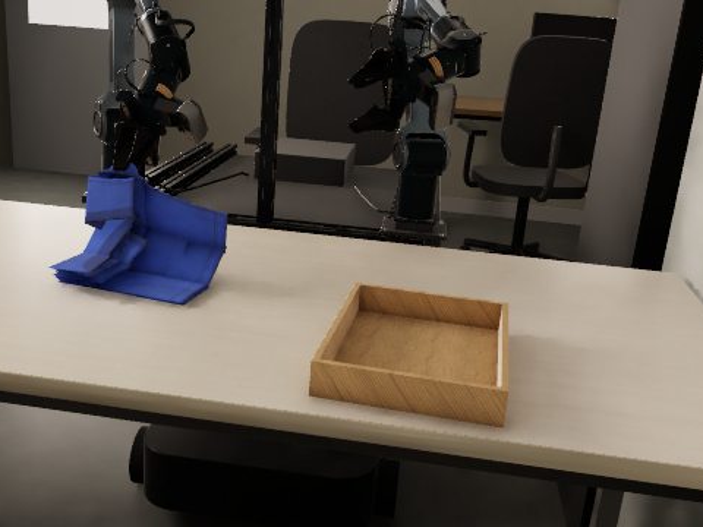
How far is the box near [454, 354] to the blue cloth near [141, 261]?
~0.51 m.
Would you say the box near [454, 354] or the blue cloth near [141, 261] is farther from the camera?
The blue cloth.
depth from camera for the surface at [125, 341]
~0.98 m.
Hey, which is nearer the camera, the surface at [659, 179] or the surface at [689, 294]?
The surface at [689, 294].
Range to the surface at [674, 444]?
~0.85 m.
